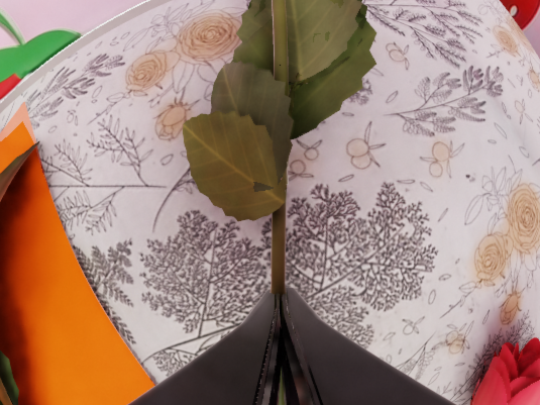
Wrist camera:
The straight-line distance between the gripper tips and the white fake flower @ 1,184 is 16.3 centimeters.
